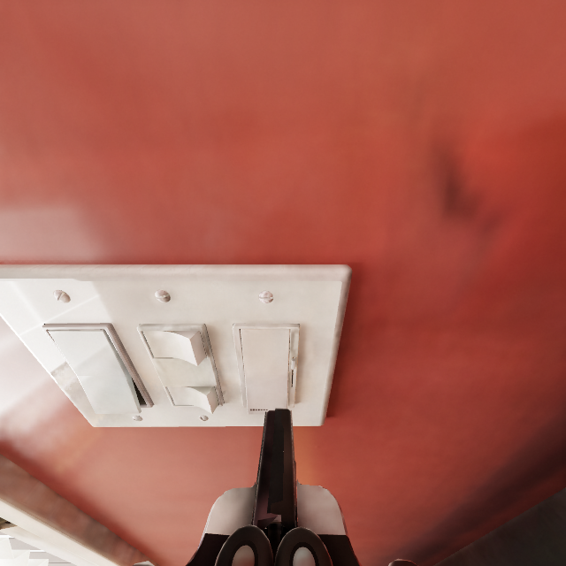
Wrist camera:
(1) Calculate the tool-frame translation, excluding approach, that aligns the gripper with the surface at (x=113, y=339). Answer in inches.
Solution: 3.3 inches to the left and 1.5 inches up
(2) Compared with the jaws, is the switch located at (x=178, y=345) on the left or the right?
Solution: Left
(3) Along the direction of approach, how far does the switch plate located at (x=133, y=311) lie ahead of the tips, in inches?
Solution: 0.2 inches
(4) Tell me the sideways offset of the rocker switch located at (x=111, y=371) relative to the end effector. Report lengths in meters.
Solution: 0.092 meters to the left
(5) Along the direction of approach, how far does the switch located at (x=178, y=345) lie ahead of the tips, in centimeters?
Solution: 1.0 centimeters
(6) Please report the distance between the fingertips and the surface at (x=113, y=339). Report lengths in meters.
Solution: 0.092 meters
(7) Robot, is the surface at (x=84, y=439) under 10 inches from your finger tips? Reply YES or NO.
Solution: YES
